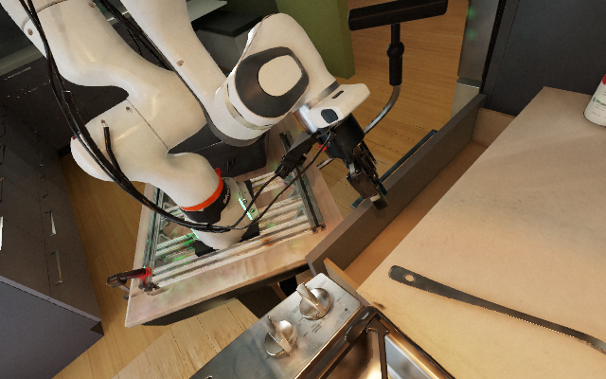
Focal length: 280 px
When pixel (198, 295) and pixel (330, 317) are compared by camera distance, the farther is pixel (198, 295).
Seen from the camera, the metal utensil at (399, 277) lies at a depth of 45.5cm.
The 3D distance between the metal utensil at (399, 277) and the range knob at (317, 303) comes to 14.4cm.
